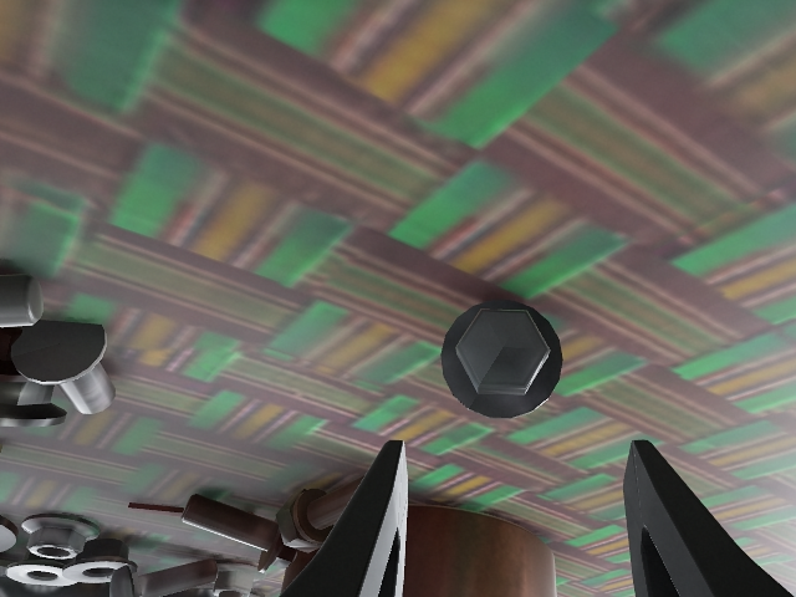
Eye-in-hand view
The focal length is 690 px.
L/R of the loose nut at 111,557 w.r.t. gripper: left
lateral correction for the grey bolt at 64,355: left
gripper advance to level with the loose nut at 111,557 (centimetres): 6.9
